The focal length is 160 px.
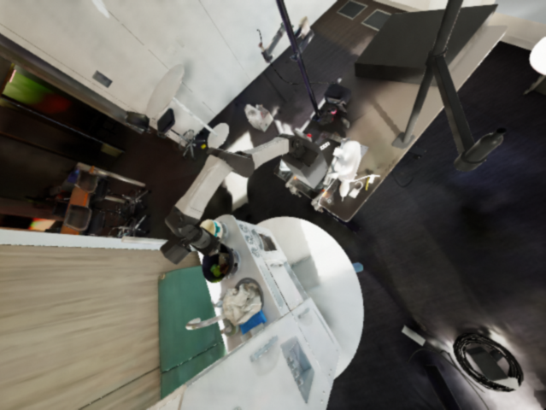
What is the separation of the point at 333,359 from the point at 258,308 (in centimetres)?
40.2

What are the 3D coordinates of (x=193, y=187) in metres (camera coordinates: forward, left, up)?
(0.448, 0.224, 0.048)

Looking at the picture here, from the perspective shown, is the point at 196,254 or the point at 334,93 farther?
the point at 196,254

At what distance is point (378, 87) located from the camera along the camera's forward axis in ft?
3.111

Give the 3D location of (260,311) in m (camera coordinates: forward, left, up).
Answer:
(0.627, 0.052, -0.420)

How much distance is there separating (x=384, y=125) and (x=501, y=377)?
167.0 centimetres

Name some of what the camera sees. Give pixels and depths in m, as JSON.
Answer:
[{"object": "white rounded gadget", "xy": [348, 153], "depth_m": 0.786}, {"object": "black bowl", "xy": [213, 260], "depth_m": 0.780}, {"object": "crumpled cloth", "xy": [250, 295], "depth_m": 0.684}]

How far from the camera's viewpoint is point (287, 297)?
0.729 m

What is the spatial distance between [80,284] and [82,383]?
23.84 inches

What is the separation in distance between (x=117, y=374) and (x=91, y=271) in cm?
76.5

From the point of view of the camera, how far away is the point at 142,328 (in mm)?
1336

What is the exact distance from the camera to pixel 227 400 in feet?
1.014

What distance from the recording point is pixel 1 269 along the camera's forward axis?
0.959 metres

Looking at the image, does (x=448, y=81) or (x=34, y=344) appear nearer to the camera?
(x=448, y=81)

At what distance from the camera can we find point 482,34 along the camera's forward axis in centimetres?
77.6

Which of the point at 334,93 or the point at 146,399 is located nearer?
the point at 334,93

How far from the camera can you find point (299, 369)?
0.548 meters

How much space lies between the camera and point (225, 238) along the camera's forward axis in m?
0.824
